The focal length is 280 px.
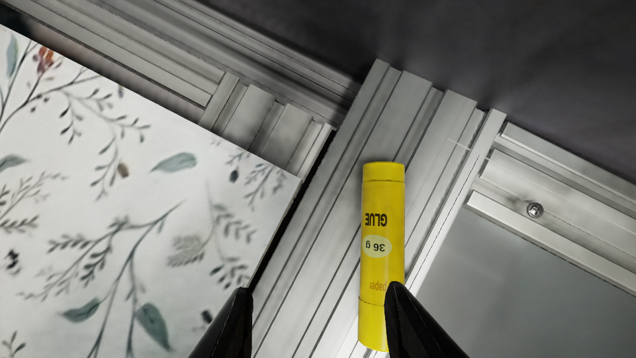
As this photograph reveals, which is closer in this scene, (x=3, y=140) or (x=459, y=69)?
(x=459, y=69)

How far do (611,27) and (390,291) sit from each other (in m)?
0.110

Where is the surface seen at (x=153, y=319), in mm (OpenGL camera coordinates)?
(-100, -86, -173)

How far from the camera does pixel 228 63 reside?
0.763 ft

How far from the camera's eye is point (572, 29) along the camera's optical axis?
96mm

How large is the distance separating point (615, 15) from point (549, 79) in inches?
1.69

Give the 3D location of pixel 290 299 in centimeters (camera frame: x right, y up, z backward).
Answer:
(-1.7, -7.5, -17.5)

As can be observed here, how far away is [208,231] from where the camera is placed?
0.574ft

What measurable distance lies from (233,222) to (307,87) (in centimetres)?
12.2

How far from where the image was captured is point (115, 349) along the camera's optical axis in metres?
0.173

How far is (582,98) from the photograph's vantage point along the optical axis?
0.128 m

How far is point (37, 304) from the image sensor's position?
176 mm

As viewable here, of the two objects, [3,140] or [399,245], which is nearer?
[399,245]

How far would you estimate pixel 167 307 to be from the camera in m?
0.173

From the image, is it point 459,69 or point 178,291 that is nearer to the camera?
point 459,69

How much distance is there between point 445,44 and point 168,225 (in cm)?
18.4

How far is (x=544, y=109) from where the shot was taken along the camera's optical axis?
15.0 centimetres
